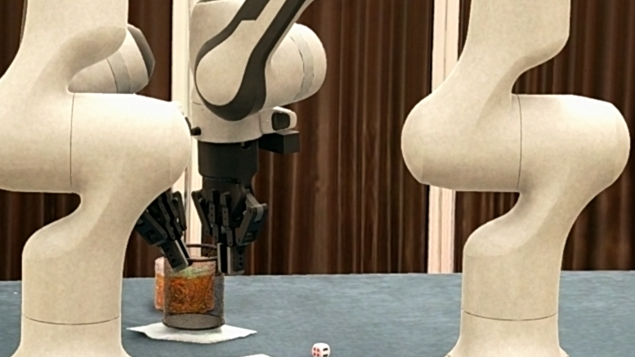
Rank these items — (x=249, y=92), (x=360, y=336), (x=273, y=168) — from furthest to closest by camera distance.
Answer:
1. (x=273, y=168)
2. (x=360, y=336)
3. (x=249, y=92)

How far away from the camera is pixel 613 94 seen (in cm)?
452.2

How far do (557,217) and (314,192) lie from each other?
1230 mm

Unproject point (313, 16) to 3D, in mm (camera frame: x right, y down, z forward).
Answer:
(-6, -243, 4456)

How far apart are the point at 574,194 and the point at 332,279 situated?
3.079 ft

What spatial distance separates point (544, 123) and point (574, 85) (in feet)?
4.12

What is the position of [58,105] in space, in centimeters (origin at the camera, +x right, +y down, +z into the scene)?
(-28.2, -7.9, 323.3)

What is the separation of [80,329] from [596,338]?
90.3 cm

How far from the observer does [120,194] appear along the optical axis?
3235 mm

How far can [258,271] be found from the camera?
447.7 cm

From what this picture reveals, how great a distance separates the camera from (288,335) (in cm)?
388.2

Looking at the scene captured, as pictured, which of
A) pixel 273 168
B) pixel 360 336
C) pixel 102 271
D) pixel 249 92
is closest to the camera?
pixel 102 271

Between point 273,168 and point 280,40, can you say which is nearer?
point 280,40

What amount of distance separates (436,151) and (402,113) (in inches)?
51.11

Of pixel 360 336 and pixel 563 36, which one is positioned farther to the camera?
pixel 360 336

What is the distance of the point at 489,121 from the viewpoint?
3.29 metres

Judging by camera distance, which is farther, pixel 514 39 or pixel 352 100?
pixel 352 100

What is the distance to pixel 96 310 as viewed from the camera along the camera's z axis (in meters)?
3.27

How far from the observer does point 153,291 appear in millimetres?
4107

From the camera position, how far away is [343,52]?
450.3 centimetres

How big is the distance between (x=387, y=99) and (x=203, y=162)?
38.09 inches

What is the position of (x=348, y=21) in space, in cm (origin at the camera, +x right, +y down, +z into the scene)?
(4.7, -23.8, 449.7)

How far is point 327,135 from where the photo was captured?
4.51 metres
